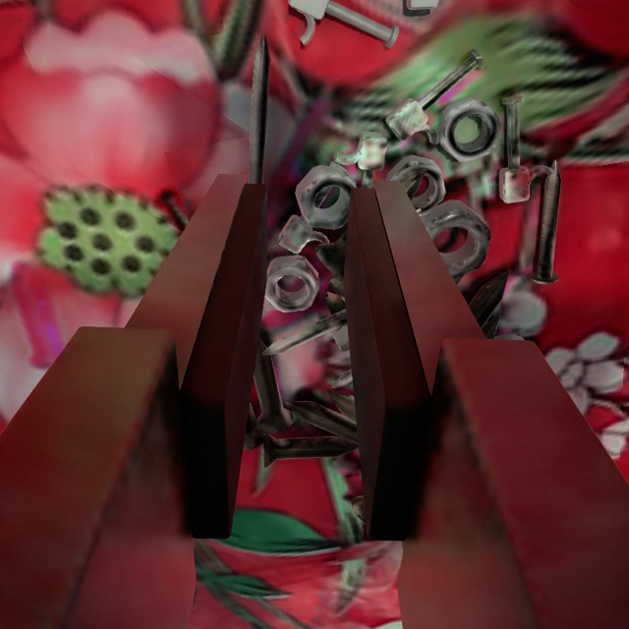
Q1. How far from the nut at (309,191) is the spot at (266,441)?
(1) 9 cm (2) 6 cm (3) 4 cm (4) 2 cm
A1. 2

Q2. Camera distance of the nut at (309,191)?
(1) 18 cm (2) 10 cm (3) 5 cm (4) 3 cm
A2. 2

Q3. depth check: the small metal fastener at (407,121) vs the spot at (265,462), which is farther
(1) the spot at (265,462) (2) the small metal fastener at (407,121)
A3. 1

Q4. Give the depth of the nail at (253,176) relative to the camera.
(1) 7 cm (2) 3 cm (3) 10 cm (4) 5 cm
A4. 3

